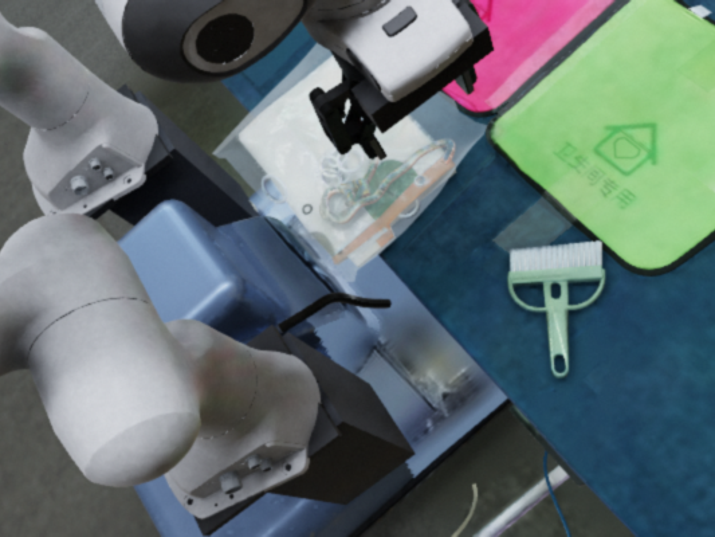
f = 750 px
Q1. Which is the far one, the light green brush near 582,269 or the surface at 322,371?
A1. the surface at 322,371

Q2. How much distance separates the camera from the surface at 6,74? Give it in cm.
A2. 87.2 cm

Q3. Between the surface at 146,156 and the light green brush near 582,269, how far is it? Give it in cm.
A3. 65.1 cm

